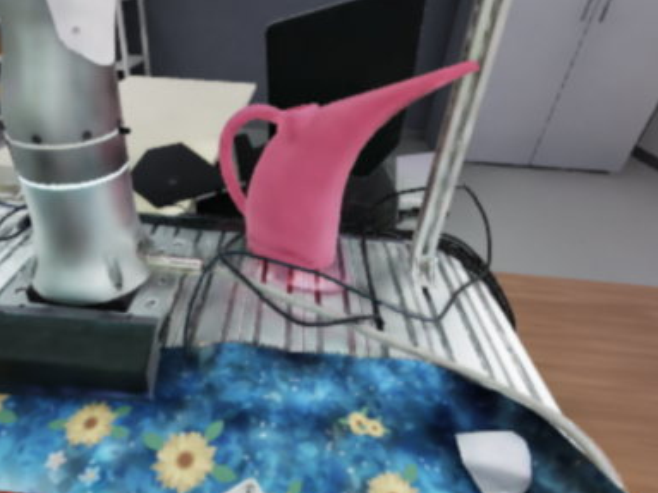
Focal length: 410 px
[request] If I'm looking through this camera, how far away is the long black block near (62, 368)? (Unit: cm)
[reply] 37.6 centimeters
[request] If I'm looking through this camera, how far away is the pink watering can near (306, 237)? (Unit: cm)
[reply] 60.1 centimeters
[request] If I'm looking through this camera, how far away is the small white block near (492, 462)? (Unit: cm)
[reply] 42.4 centimeters
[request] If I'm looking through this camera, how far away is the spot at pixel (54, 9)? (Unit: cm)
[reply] 30.0 centimeters
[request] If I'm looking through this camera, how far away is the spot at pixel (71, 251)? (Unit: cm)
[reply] 43.5 centimeters
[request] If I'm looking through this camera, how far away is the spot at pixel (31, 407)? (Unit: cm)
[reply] 38.9 centimeters
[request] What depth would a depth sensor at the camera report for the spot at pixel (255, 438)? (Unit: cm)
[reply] 41.4 centimeters
